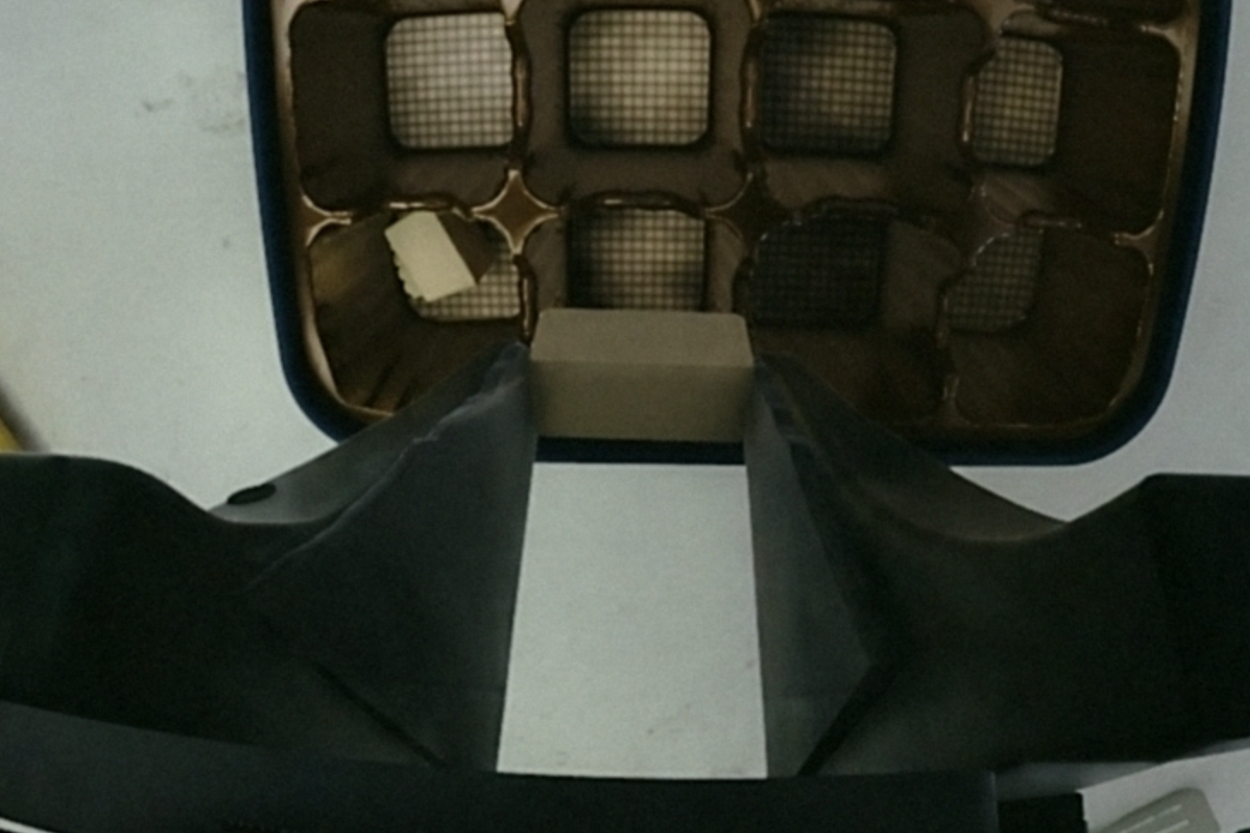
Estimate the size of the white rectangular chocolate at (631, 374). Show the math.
Real size ≈ 3.5 cm
Opposite edges: (530, 371), (752, 378)
Apparent size = sqrt((752 - 530)^2 + (378 - 371)^2) = 222 px
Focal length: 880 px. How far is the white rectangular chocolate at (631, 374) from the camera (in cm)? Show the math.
Distance from the camera = focal length * real size / apparent size = 880 * 3.5 / 222 = 13.9 cm
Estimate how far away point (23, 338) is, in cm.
22.5
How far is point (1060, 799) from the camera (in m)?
0.074
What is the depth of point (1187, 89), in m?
0.142
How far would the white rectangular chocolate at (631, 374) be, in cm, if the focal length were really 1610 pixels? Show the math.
Distance from the camera = focal length * real size / apparent size = 1610 * 3.5 / 222 = 25.4 cm
